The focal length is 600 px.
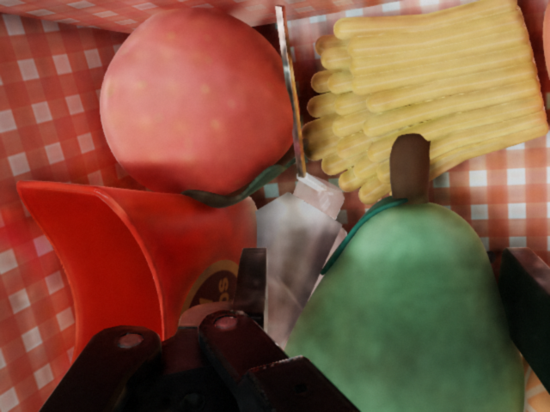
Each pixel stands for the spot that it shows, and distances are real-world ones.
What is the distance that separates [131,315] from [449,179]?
0.334ft

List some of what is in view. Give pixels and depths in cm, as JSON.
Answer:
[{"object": "yellow toy fries", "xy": [471, 64], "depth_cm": 15.1}, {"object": "red plush fruit", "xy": [173, 73], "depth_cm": 14.0}]

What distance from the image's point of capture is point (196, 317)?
0.132m

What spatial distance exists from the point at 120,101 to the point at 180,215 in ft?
0.100

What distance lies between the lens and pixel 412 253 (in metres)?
0.151

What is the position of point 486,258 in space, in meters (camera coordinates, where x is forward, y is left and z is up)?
(0.157, -0.056, -0.014)

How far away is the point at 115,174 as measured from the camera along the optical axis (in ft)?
0.558

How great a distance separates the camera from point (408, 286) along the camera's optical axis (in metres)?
0.151

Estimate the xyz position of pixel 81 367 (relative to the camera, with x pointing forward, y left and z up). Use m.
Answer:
(0.106, 0.034, -0.029)

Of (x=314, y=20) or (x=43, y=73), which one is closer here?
(x=43, y=73)

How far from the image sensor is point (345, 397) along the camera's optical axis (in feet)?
0.299

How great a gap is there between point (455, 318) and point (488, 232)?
0.136 feet

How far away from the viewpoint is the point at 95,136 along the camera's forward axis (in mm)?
163

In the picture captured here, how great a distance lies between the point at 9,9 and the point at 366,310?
0.111 metres

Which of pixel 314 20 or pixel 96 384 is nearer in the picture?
pixel 96 384

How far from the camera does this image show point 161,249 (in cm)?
13.8

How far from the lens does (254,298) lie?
13.5 cm

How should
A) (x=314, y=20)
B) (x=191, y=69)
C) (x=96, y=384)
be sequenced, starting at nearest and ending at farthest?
(x=96, y=384), (x=191, y=69), (x=314, y=20)
